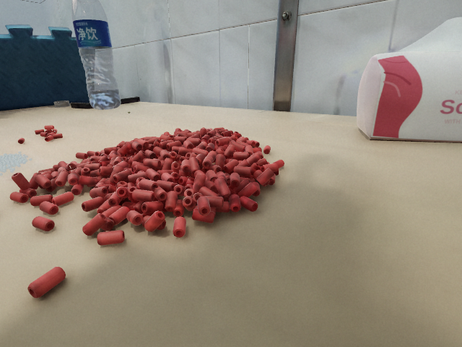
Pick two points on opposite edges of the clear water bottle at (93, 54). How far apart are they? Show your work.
Real size ≈ 6.3 cm
Endpoints: (80, 57), (112, 50)
Size in pixels = √((112 - 80)² + (57 - 50)²) = 33 px
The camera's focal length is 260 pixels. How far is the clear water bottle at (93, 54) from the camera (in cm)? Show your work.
Depth = focal length × real size / size in pixels = 260 × 6.3 / 33 = 49.6 cm
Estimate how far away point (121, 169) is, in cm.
15.6
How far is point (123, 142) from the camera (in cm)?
24.1
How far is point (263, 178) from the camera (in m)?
0.156
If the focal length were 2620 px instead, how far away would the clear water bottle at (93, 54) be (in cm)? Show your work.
Depth = focal length × real size / size in pixels = 2620 × 6.3 / 33 = 500.2 cm
